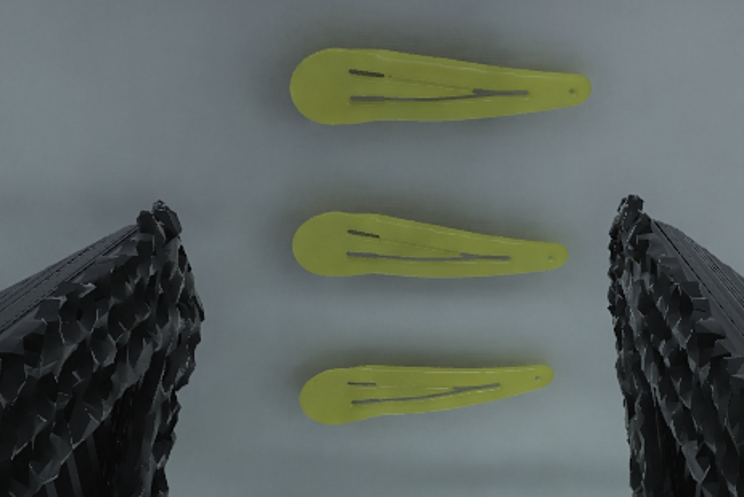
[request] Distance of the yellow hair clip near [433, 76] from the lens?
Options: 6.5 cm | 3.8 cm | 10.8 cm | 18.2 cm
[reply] 18.2 cm
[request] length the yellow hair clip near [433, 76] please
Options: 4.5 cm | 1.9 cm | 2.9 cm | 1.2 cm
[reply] 4.5 cm
